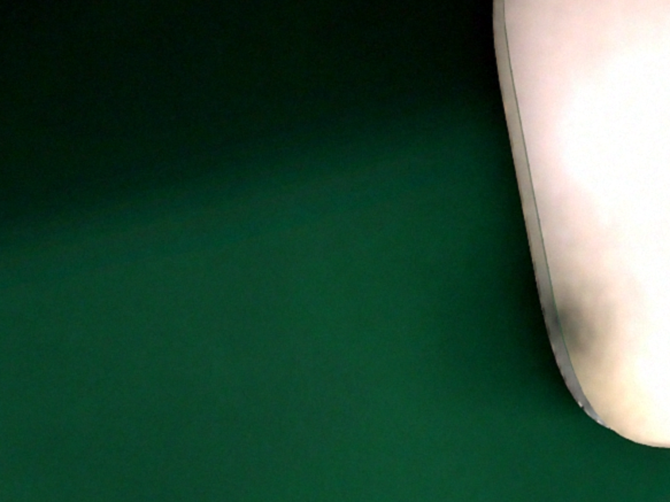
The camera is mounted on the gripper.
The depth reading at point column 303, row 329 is 17.5 centimeters.
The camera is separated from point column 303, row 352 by 17.4 centimeters.
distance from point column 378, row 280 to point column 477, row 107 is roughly 4.0 centimeters
